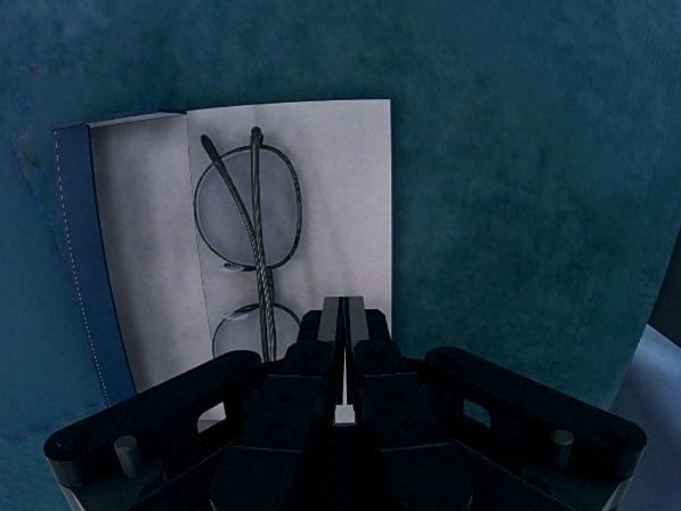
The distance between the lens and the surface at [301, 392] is 3.4 inches.
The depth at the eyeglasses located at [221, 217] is 7.1 inches.
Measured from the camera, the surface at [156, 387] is 3.7 inches away.
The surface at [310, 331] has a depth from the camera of 5.3 inches.
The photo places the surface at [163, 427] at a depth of 3.3 inches.
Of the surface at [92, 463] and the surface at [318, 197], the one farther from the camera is the surface at [318, 197].
